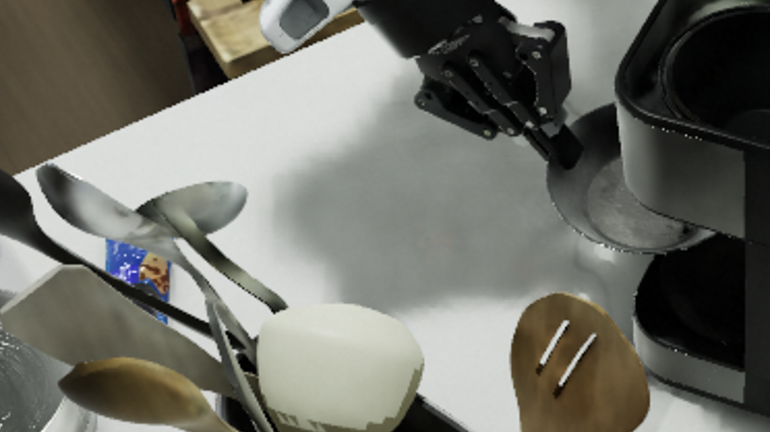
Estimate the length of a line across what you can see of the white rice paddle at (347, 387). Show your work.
Physical size: about 8.9 cm
Edge pixels: (256, 352), (407, 410)
Apparent size = sqrt((407 - 256)^2 + (410 - 352)^2) = 162 px
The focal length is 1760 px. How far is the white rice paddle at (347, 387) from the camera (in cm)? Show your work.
Distance from the camera = focal length * physical size / apparent size = 1760 * 8.9 / 162 = 96.7 cm
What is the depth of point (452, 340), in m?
1.18
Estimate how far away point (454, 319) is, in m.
1.19
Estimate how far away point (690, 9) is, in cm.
106.4
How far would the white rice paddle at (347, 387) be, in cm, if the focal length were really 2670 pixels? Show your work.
Distance from the camera = focal length * physical size / apparent size = 2670 * 8.9 / 162 = 146.7 cm
